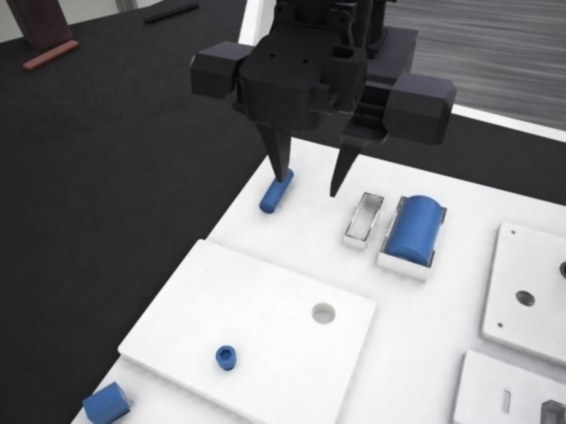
Quick one: depth of the small blue fastener @ [227, 358]?
=> about 27.5 cm
Quick one: depth of the large blue cylinder @ [417, 226]?
=> about 32.9 cm
Quick one: depth of the flat elongated bar @ [37, 62]?
=> about 59.7 cm
Quick one: depth of the thin blue rod @ [275, 196]?
=> about 38.5 cm
Quick one: depth of the black marker @ [151, 18]?
=> about 67.6 cm
Quick one: depth of point [166, 196]?
=> about 41.8 cm
Compute the depth of point [119, 406] in camera coordinates.
=> about 26.3 cm
